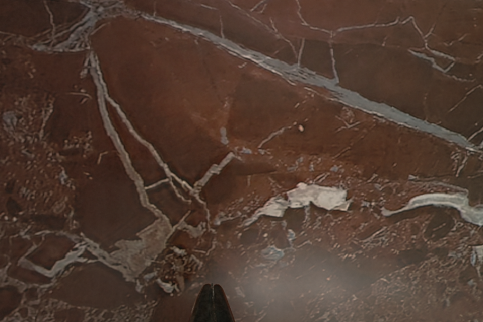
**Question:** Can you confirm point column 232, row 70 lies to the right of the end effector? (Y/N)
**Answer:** Y

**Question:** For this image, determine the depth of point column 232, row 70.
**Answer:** 108 mm

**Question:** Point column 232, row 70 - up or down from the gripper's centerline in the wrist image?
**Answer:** up

